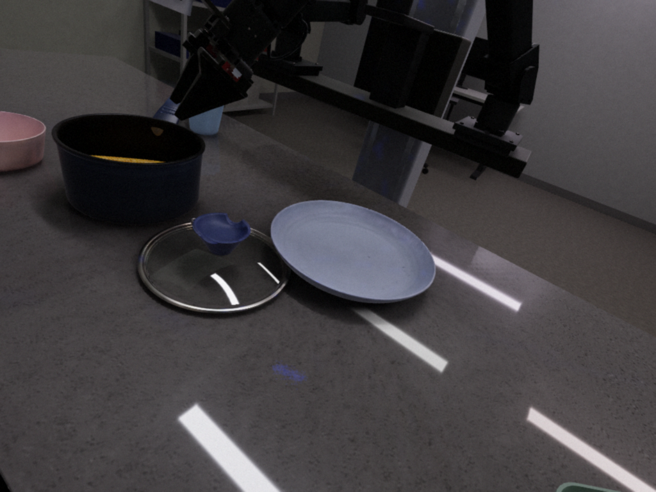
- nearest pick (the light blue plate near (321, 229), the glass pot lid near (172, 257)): the glass pot lid
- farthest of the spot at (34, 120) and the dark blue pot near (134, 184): the spot at (34, 120)
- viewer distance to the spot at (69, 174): 41.4 cm
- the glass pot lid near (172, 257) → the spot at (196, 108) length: 17.0 cm
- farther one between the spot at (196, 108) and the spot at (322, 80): the spot at (322, 80)
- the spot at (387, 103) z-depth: 79.6 cm
